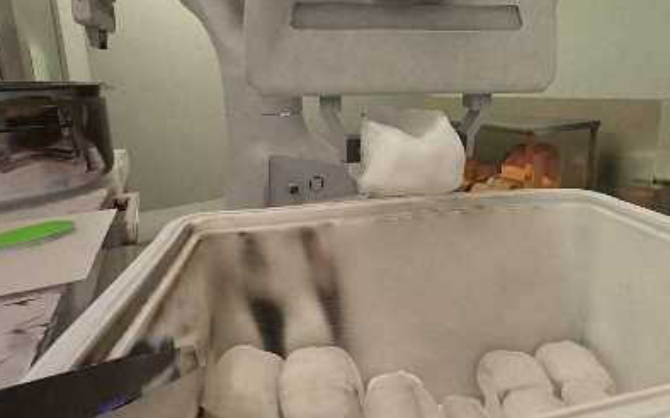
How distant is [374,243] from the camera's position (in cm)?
41.5

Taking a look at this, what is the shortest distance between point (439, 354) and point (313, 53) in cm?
37.3

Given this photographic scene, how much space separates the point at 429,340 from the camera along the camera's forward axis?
44.9cm

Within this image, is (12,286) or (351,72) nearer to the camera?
(351,72)

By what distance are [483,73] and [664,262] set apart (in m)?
0.292

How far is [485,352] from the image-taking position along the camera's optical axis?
461 millimetres

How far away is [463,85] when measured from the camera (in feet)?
0.746

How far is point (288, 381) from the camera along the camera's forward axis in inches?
14.61

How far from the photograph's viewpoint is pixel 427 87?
229mm

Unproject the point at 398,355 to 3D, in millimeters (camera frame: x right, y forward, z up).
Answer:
(81, 450, -159)

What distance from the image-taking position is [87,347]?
0.224 meters

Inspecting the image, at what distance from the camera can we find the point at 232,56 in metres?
0.517

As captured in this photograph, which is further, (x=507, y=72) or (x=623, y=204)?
(x=623, y=204)

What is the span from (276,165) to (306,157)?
0.045 metres

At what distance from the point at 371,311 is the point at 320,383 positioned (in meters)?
0.094

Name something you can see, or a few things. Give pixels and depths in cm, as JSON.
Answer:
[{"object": "green spatula", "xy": [0, 238], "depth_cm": 58.5}, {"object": "white rounded block", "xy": [415, 162], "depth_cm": 22.0}]

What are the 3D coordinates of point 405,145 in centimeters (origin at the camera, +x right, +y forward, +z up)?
(4.5, 22.0, 4.0)

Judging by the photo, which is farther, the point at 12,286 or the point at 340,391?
the point at 12,286
